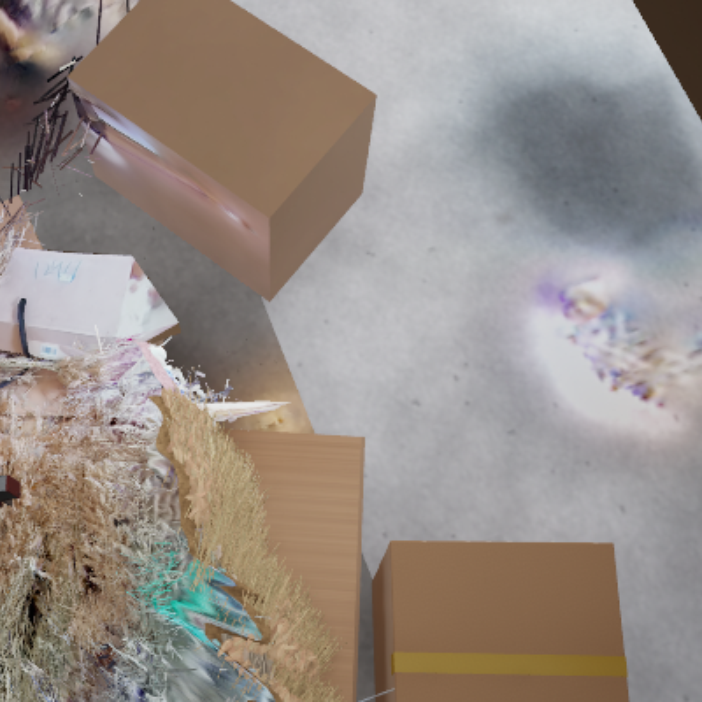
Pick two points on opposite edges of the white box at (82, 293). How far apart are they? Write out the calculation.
True size ≈ 26.4 cm
Edge pixels: (79, 343), (86, 252)
Apparent size = √((86 - 79)² + (343 - 252)²) = 91 px
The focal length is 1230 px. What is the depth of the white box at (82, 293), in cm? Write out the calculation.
Depth = focal length × true size / apparent size = 1230 × 26.4 / 91 = 356.8 cm
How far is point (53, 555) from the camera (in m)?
3.192
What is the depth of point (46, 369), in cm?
342.8
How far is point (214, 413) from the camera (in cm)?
320.7
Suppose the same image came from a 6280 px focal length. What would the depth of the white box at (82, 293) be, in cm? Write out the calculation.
Depth = focal length × true size / apparent size = 6280 × 26.4 / 91 = 1821.9 cm
